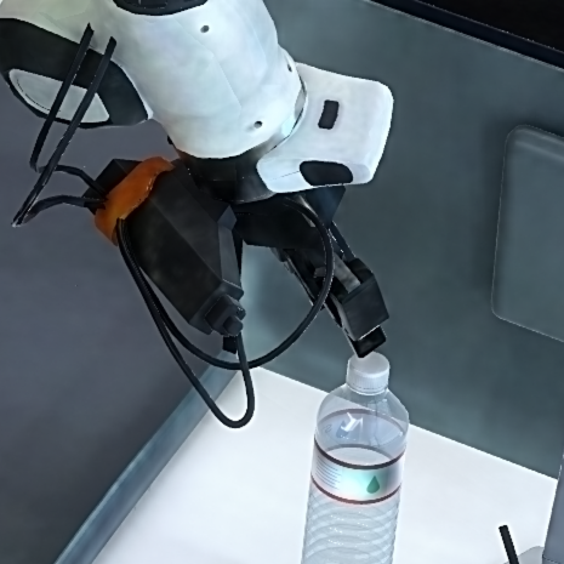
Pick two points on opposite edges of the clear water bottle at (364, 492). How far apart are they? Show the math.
True size ≈ 5.8 cm
Edges: (309, 486), (399, 496)
Apparent size = √((399 - 309)² + (496 - 486)²) = 91 px
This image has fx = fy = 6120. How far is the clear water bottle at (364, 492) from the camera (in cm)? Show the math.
Depth = focal length · true size / apparent size = 6120 · 5.8 / 91 = 390.1 cm
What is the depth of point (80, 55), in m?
3.596
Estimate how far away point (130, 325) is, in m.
4.195
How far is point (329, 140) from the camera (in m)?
3.645
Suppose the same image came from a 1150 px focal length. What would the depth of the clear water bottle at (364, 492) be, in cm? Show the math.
Depth = focal length · true size / apparent size = 1150 · 5.8 / 91 = 73.3 cm
